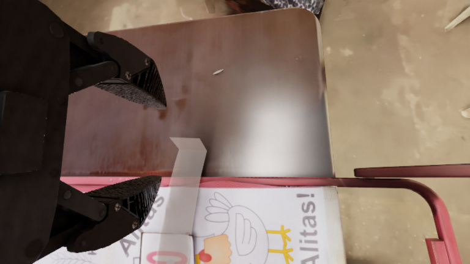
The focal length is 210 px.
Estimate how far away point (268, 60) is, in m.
0.361
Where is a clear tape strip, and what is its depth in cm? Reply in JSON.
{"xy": [179, 242], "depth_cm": 28.6}
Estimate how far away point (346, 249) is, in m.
0.935
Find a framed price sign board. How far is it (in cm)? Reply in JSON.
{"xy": [253, 211], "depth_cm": 28.4}
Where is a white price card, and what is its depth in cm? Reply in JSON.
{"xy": [150, 252], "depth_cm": 29.6}
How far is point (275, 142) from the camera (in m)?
0.328
